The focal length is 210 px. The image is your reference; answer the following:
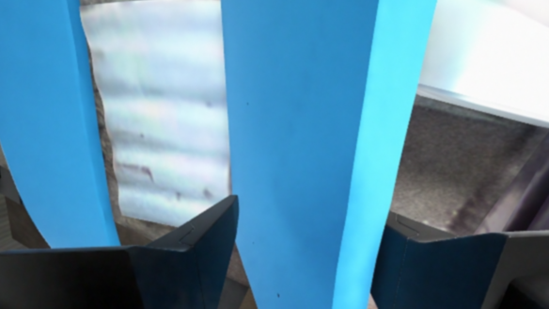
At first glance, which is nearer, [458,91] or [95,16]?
[458,91]

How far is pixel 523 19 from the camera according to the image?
115mm

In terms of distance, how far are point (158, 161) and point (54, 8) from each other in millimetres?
193

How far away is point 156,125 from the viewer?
0.247 metres

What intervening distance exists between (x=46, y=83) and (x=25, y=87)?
41 millimetres

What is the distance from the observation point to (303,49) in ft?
0.232

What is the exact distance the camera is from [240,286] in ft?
1.004

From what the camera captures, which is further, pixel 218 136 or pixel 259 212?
pixel 218 136

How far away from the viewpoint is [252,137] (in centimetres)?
13.9

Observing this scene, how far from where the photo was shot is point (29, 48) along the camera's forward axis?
0.250 m

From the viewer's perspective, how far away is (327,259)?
0.228 ft

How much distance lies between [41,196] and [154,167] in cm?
24.1

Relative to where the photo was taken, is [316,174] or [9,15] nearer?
[316,174]

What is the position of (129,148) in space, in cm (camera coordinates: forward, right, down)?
(27.2, -19.2, -0.7)

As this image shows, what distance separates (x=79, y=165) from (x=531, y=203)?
479mm

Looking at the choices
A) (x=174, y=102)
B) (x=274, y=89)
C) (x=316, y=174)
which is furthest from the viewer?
(x=174, y=102)

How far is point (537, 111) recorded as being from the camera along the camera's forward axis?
4.65 inches

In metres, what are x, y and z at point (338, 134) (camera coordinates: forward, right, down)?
(0.058, 0.018, -0.005)

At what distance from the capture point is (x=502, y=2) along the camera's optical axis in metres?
0.118

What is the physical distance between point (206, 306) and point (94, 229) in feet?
1.247

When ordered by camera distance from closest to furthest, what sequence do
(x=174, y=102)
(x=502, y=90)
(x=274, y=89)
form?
(x=274, y=89)
(x=502, y=90)
(x=174, y=102)

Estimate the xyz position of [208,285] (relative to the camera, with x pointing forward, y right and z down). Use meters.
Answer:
(0.066, -0.022, 0.043)

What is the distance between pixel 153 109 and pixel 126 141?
2.63 inches
